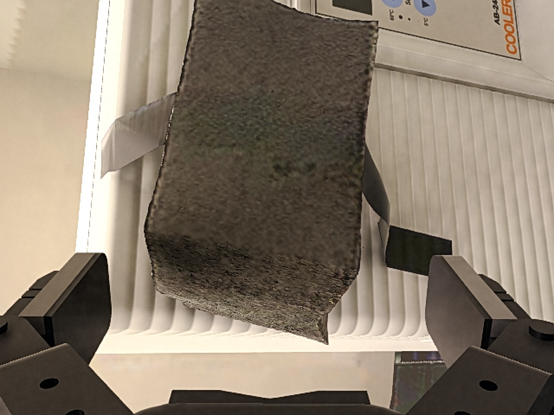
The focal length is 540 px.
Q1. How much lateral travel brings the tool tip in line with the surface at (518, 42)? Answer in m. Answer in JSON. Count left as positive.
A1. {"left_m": -0.139}

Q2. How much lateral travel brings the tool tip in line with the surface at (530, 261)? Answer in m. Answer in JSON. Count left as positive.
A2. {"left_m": -0.128}

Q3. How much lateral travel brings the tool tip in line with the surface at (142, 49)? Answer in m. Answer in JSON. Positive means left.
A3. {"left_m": 0.053}

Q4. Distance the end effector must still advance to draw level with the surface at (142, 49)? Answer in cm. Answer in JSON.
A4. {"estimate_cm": 9.9}

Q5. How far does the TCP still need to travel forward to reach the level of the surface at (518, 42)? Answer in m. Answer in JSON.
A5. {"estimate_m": 0.178}

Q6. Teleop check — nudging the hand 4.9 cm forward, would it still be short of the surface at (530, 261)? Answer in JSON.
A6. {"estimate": true}

